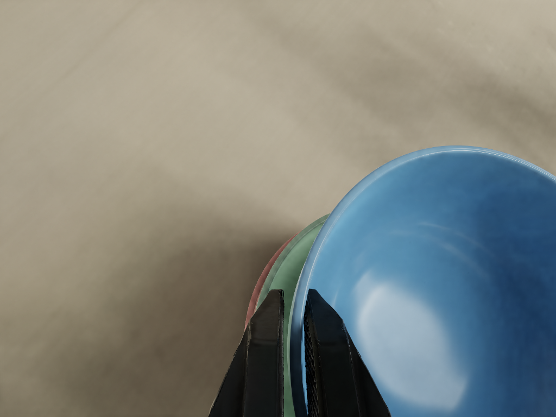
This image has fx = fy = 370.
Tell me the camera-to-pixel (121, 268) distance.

about 8.8 in

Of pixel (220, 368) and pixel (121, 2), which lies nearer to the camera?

pixel (220, 368)

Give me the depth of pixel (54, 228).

about 8.6 in

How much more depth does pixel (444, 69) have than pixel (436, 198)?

about 7.1 in

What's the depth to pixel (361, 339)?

about 5.9 in

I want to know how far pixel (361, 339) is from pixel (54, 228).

about 7.3 in

